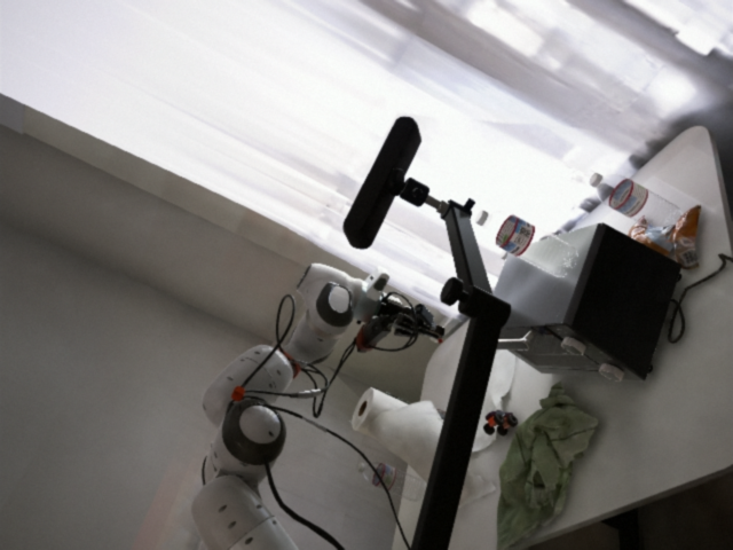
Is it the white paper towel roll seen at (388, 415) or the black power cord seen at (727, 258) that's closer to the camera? The black power cord
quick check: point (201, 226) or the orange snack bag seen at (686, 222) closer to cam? The orange snack bag seen at (686, 222)
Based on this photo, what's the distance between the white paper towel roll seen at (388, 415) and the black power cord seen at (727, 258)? 0.9 metres
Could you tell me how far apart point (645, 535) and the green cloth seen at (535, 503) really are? 1.0 metres
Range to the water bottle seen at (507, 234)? 1.2 metres
